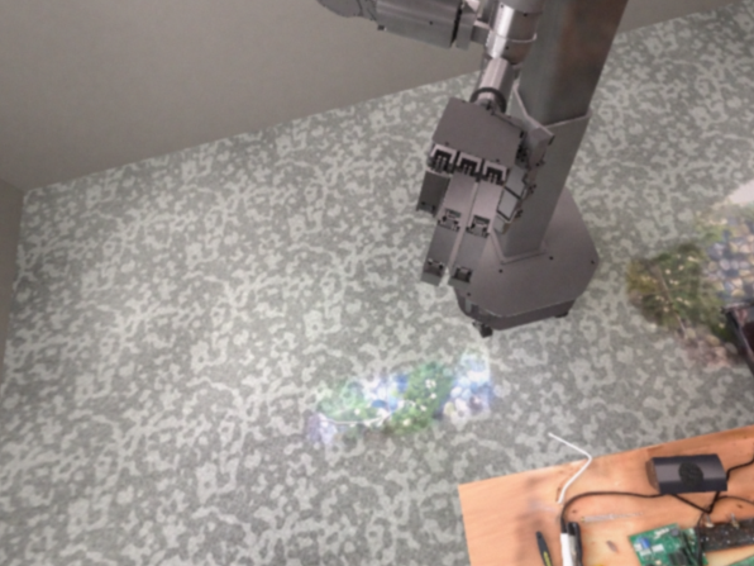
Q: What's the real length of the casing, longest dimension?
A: 5.5 inches.
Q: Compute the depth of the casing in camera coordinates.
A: 32.3 inches.
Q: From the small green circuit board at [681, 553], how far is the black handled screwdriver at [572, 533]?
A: 8.6 inches.
